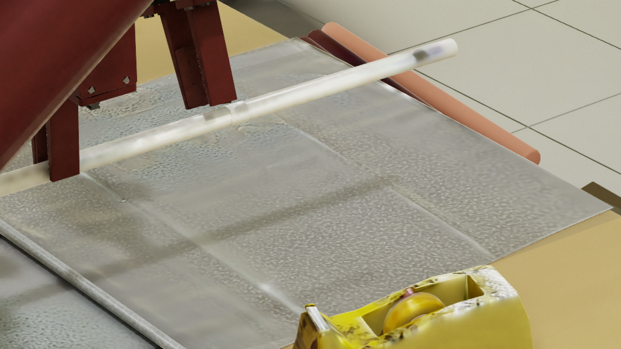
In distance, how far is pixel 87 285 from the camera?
1690 millimetres

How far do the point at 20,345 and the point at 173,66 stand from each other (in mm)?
514

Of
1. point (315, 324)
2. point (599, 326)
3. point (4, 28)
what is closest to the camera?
point (4, 28)

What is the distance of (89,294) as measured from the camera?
1686 mm

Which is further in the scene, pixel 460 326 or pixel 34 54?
pixel 460 326

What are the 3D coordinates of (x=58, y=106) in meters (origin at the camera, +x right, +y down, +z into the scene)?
(-0.119, -0.032, 1.039)

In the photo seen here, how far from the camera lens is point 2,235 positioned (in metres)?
1.777

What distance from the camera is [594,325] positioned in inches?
66.04

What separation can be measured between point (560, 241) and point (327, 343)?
310 mm

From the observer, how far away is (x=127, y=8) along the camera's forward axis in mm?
1038

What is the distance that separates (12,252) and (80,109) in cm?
27.1

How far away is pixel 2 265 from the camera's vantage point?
1734 millimetres

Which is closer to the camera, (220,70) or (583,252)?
(220,70)

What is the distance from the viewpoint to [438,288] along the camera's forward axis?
1619 millimetres

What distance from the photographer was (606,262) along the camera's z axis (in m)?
1.766

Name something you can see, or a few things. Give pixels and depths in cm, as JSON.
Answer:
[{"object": "thin grey rod", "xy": [99, 294], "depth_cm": 167.8}, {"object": "long white tube", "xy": [280, 101], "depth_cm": 164.4}]

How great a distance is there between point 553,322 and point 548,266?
0.280ft

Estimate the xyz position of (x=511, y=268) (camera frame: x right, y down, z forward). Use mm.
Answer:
(160, 75, 1753)
